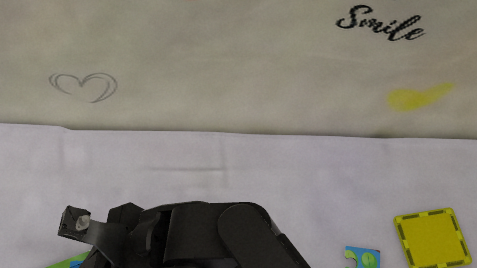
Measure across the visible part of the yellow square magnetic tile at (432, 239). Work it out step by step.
True size ≈ 7.7 cm
Endpoints: (401, 245), (462, 235)
Size in the image = √((462 − 401)² + (245 − 235)²) = 62 px
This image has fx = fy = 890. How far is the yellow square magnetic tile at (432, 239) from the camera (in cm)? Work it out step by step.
Depth = focal length × true size ÷ size in the image = 890 × 7.7 ÷ 62 = 110.5 cm
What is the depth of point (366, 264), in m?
1.04
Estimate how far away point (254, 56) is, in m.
0.98
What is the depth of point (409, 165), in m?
1.11
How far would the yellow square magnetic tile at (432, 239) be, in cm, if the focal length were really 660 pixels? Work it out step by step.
Depth = focal length × true size ÷ size in the image = 660 × 7.7 ÷ 62 = 82.0 cm
